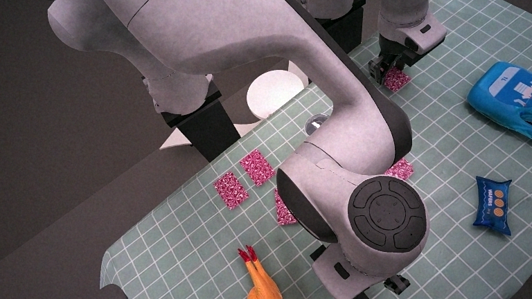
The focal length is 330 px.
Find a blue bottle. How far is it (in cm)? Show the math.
Position in the image: (515, 97)
Endpoints: (496, 123), (521, 67)
Apparent span = sqrt((521 - 496)^2 + (123 - 67)^2) = 61 px
Actual span ≈ 13.7 cm
Distance = focal length * actual span / apparent span = 330 * 13.7 / 61 = 74.1 cm
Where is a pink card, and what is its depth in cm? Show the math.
Position in the image: (224, 183)
Endpoints: (221, 197), (240, 183)
Apparent span = sqrt((240 - 221)^2 + (197 - 183)^2) = 24 px
Actual span ≈ 5.6 cm
Distance = focal length * actual span / apparent span = 330 * 5.6 / 24 = 77.0 cm
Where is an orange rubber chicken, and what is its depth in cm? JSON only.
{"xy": [261, 284], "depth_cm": 63.8}
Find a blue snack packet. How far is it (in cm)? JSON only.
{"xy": [490, 214], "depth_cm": 64.7}
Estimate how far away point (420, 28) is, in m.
0.627
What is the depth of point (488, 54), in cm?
82.3
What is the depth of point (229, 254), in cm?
74.8
